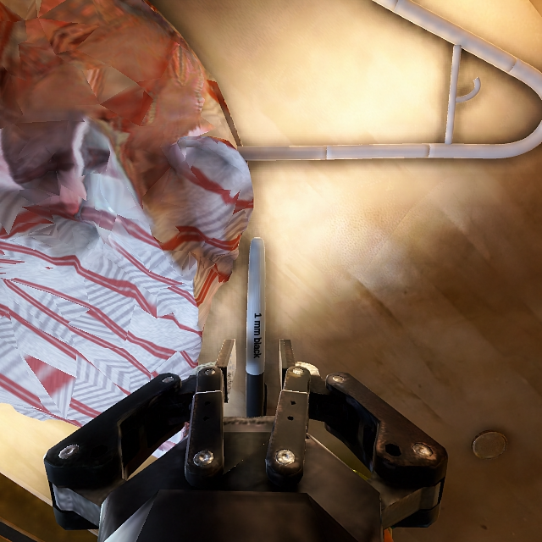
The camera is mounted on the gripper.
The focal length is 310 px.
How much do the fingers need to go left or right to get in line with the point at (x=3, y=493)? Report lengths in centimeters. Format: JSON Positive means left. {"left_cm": 26.6}
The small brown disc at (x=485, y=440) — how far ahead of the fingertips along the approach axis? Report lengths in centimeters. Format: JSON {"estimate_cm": 0.7}
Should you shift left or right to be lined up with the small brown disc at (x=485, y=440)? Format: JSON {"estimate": "right"}
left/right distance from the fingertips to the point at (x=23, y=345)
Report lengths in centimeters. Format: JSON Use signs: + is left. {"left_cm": 15.4}
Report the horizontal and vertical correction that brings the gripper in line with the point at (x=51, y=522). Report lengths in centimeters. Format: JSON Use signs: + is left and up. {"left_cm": 22.5, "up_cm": -23.9}
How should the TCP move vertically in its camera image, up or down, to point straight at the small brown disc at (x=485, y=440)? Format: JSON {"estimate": "down"}
